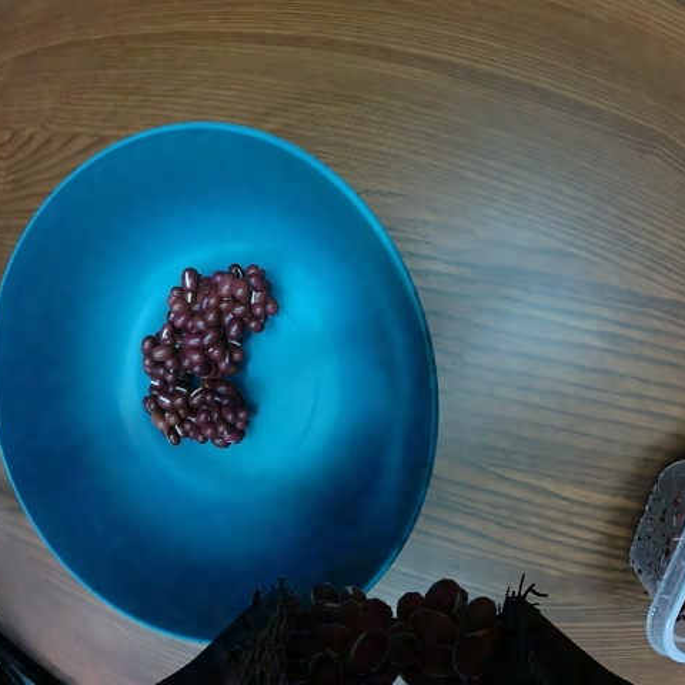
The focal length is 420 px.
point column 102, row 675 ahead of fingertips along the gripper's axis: 8.5 cm.
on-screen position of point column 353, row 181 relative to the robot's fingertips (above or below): Above.
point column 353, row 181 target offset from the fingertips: 2.4 cm to the left, 11.5 cm up, 15.6 cm forward.
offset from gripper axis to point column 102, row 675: 25.9 cm to the left, 25.2 cm down.
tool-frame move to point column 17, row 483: 14.5 cm to the left, 0.0 cm up, 2.8 cm forward.
